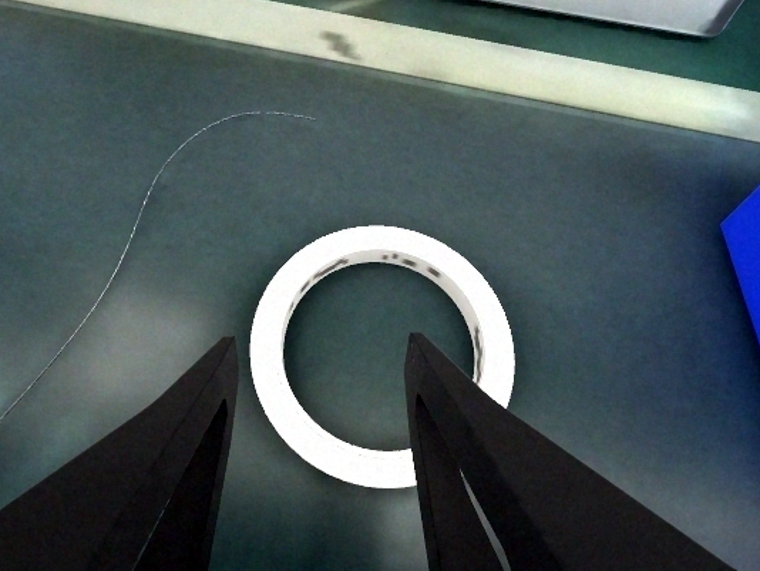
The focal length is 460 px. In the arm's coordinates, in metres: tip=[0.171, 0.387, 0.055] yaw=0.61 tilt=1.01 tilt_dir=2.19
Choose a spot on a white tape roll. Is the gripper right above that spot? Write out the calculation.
White tape roll: at (495, 326)
Where the gripper would land: (320, 393)
Error right in the image ~ 0.066 m
Error up in the image ~ 0.023 m
Image right, in the arm's axes = (cos(yaw), sin(yaw)) = (cos(0.61), sin(0.61)) = (0.820, 0.573)
Image up, in the arm's axes = (-sin(yaw), cos(yaw)) = (-0.573, 0.820)
Move = error right * image right + error up * image up = 0.066 * (0.820, 0.573) + 0.023 * (-0.573, 0.820) = (0.041, 0.057) m
New position = tip + move = (0.171, 0.387) + (0.041, 0.057) = (0.212, 0.444) m
Length of the move = sqrt(0.041**2 + 0.057**2) = 0.070 m
Lined up (within 0.02 m)? 0.070 >= 0.02, so no
